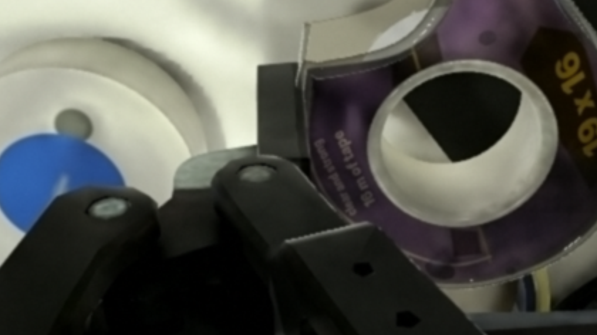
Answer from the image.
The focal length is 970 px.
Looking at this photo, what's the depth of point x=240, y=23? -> 21.7 cm
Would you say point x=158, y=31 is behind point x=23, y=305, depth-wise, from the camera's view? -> Yes
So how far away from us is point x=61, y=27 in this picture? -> 21.8 cm
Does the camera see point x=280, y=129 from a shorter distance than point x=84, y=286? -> No
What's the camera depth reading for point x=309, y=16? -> 21.6 cm
